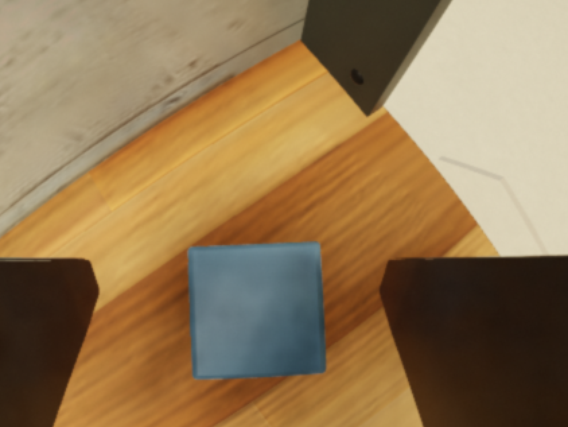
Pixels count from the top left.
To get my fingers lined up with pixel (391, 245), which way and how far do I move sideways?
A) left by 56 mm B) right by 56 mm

B

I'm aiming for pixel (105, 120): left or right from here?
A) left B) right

A

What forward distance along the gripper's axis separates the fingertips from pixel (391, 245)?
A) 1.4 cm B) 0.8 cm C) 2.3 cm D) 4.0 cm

D

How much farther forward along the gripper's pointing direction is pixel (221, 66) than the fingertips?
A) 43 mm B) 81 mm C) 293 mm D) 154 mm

B

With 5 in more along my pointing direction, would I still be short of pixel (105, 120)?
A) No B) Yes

A

